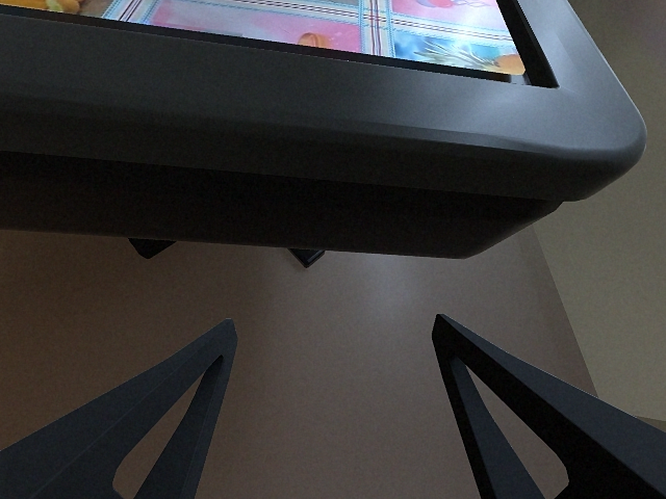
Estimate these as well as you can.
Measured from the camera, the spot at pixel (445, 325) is ten centimetres away.
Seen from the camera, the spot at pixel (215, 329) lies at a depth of ten centimetres.
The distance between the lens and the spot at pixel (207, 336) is nine centimetres.
